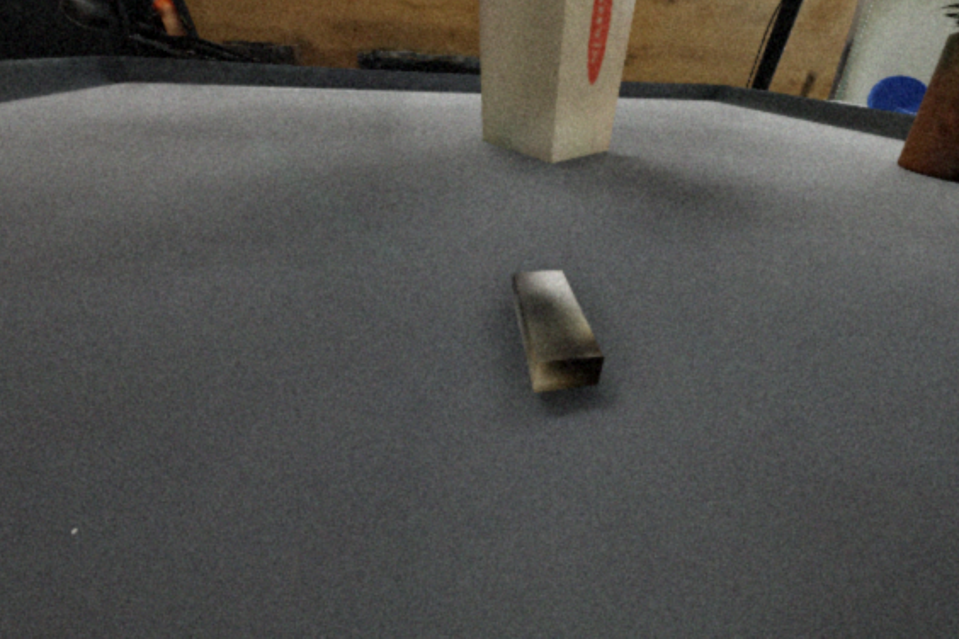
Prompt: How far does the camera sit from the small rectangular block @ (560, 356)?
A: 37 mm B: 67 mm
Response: B

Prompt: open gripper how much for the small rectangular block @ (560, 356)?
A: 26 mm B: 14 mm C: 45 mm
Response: B

